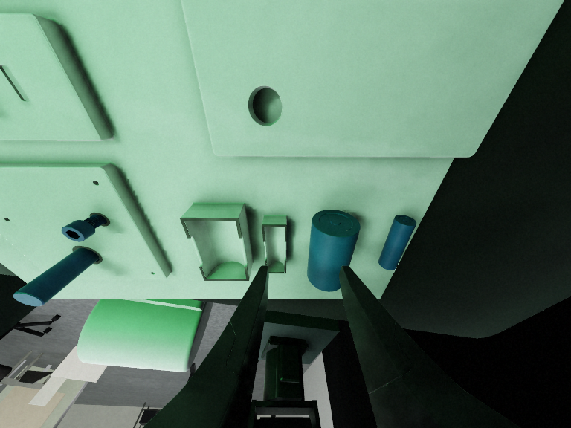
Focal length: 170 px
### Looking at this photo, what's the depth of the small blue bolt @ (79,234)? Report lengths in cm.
approx. 11.2 cm

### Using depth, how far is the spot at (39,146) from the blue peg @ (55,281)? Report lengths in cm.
approx. 9.2 cm

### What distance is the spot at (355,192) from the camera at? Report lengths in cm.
approx. 12.7 cm

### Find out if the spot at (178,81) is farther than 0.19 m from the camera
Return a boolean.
false

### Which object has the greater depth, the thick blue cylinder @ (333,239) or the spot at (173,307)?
the spot at (173,307)

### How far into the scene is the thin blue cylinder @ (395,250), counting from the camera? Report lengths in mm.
approx. 140 mm

